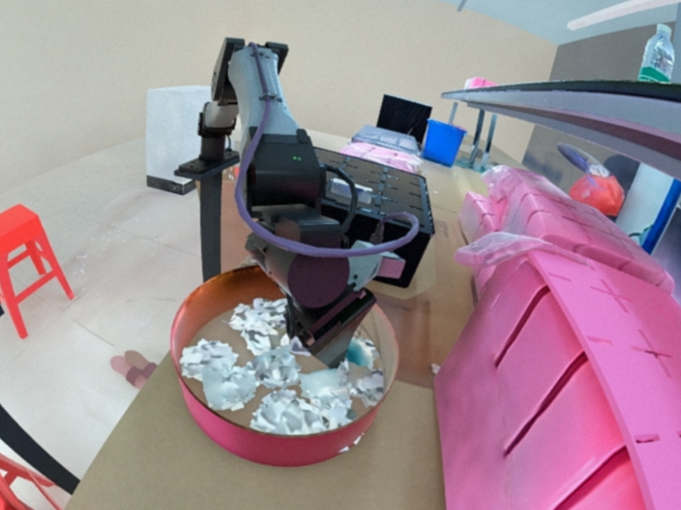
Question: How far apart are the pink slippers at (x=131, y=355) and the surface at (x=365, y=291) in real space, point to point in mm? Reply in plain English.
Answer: As the crow flies, the pink slippers at (x=131, y=355) to the surface at (x=365, y=291) is 1209 mm.

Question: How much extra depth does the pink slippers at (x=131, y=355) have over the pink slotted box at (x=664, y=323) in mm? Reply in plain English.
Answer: Subtracting the depth of the pink slotted box at (x=664, y=323) from that of the pink slippers at (x=131, y=355) gives 888 mm.

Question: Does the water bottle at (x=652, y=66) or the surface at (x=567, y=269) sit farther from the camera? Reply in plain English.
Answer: Given the water bottle at (x=652, y=66) and the surface at (x=567, y=269), the farther one from the lens is the water bottle at (x=652, y=66).

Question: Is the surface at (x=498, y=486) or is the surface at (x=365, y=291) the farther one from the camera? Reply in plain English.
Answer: Seen from the camera, of the surface at (x=498, y=486) and the surface at (x=365, y=291) the further one is the surface at (x=365, y=291).

